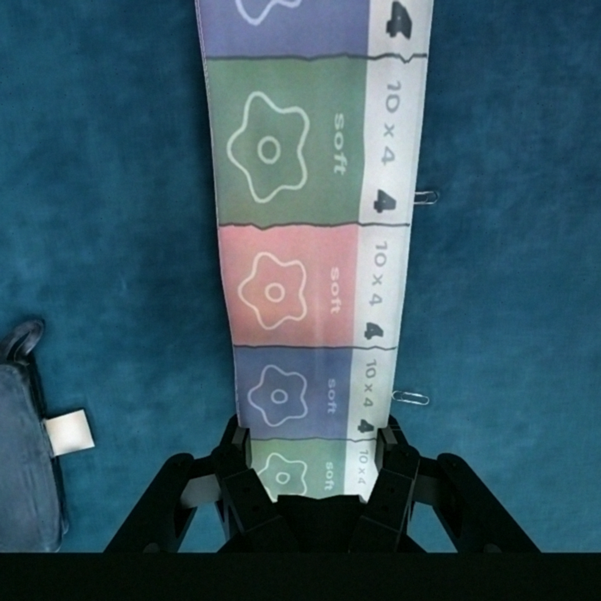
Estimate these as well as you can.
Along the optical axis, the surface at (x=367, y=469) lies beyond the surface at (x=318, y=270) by 1.6 inches.
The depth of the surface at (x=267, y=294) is 5.3 inches.
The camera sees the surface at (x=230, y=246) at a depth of 5.0 inches.
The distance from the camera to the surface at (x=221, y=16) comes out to 4.1 inches.
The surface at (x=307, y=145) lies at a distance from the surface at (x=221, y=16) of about 1.8 inches.
